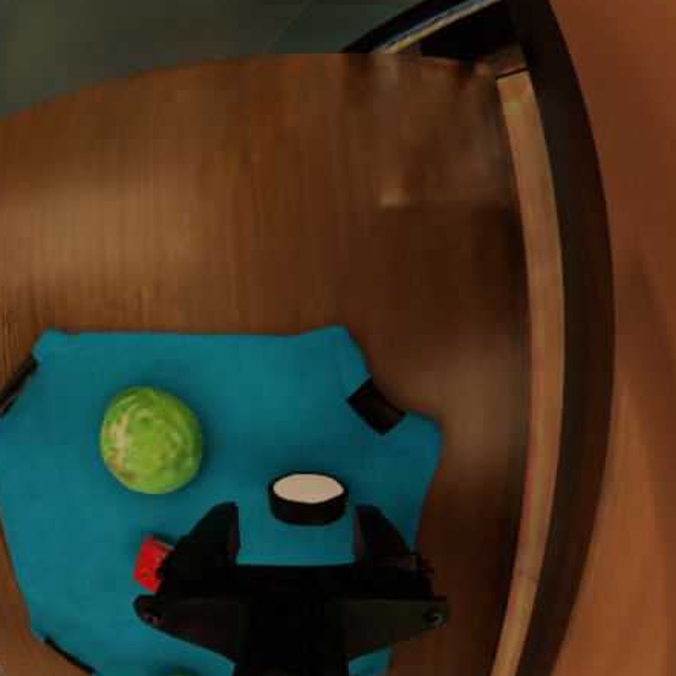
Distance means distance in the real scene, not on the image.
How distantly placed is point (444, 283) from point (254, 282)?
10.7cm

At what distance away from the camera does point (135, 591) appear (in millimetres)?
213

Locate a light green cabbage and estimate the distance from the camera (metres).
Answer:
[181, 439], 0.195 metres

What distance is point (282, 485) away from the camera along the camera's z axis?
7.92 inches

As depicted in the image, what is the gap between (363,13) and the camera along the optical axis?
0.39 metres

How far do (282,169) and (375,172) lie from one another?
53 mm

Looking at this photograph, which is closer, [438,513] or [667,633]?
[667,633]

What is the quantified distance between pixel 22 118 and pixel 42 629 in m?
0.40

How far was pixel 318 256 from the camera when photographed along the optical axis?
221 millimetres

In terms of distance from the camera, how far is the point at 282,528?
0.728 feet

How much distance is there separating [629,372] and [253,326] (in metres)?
0.18

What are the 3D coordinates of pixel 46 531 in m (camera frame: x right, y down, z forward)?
(-0.198, 0.130, 0.205)

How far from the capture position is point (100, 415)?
20.8cm

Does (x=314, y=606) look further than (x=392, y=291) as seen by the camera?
No

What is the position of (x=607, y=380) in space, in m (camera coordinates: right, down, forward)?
(0.083, 0.011, 0.106)

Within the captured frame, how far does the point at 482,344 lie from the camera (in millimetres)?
232

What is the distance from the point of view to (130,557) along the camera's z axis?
0.21 m
